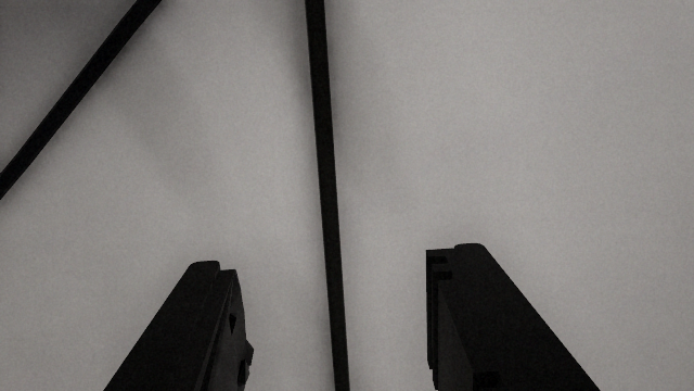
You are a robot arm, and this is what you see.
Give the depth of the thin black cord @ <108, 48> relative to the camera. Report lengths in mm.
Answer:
Seen from the camera, the thin black cord @ <108, 48> lies at a depth of 84mm.
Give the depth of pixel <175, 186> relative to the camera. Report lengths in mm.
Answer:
Seen from the camera, pixel <175, 186> lies at a depth of 95mm.
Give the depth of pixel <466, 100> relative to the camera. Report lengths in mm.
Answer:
Seen from the camera, pixel <466, 100> lies at a depth of 91mm.
